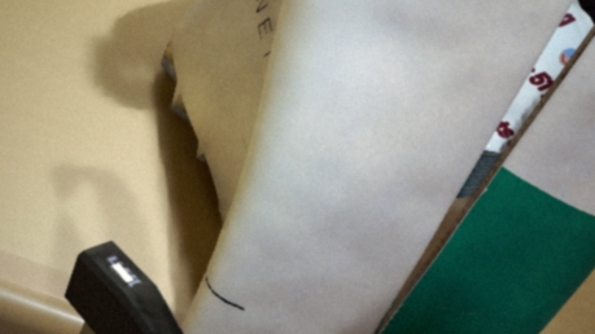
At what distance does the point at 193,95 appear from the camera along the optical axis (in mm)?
748

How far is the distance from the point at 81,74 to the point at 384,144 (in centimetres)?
28.3

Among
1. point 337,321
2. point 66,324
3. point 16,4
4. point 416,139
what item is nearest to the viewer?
point 416,139

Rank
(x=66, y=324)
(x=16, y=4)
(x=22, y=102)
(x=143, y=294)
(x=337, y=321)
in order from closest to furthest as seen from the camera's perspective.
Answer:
1. (x=143, y=294)
2. (x=337, y=321)
3. (x=66, y=324)
4. (x=22, y=102)
5. (x=16, y=4)

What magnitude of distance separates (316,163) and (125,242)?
169 millimetres

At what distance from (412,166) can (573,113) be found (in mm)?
65

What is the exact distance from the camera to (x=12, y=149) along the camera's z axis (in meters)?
0.699

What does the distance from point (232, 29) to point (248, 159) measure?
0.180 m

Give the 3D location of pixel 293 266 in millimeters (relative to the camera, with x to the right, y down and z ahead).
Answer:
(-2, 41, 567)

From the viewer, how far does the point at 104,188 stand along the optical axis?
70.1 cm

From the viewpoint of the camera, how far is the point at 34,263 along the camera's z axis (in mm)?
643

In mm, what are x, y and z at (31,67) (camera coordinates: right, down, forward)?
(-144, -54, 756)

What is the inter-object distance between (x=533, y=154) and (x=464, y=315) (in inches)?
3.47

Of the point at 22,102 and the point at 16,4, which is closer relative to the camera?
the point at 22,102

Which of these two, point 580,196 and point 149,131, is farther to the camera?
point 149,131

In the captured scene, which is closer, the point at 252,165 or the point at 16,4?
the point at 252,165

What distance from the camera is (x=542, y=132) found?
0.526 meters

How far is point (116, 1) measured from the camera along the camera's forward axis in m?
0.836

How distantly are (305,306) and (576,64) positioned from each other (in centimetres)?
15.6

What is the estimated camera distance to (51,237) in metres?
0.660

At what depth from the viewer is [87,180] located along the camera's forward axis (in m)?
0.701

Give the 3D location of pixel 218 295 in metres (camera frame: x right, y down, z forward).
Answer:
(-0.033, 0.054, 0.582)

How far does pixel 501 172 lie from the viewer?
1.763 feet
